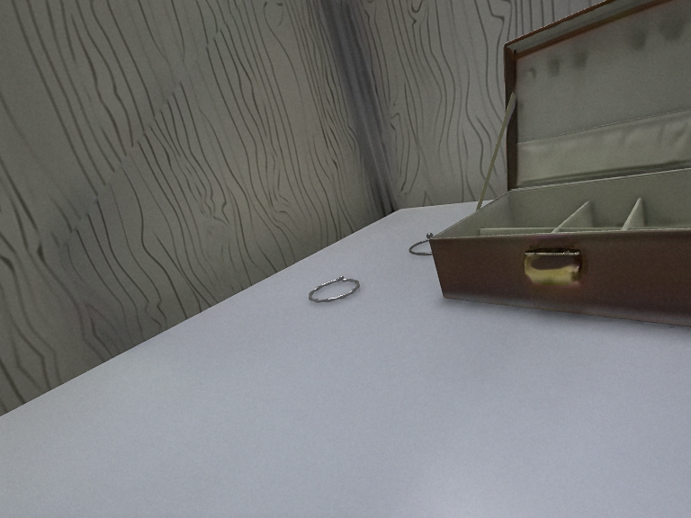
The silver bangle bracelet at pixel (345, 295) is more remote from the camera than point (646, 503) by 31 cm.
Along the camera's viewing axis, point (457, 512) is 19 cm out.
Point (336, 424) is at a depth of 27 cm.
The distance of the silver bangle bracelet at pixel (345, 295) from point (451, 293) is about 13 cm.
Comparing point (466, 406) with point (451, 293), the object at greater depth is point (451, 293).
Of point (453, 317) and point (107, 478), the one with the larger depth is point (453, 317).
Going straight from point (646, 503) to point (466, 406) covers 10 cm.
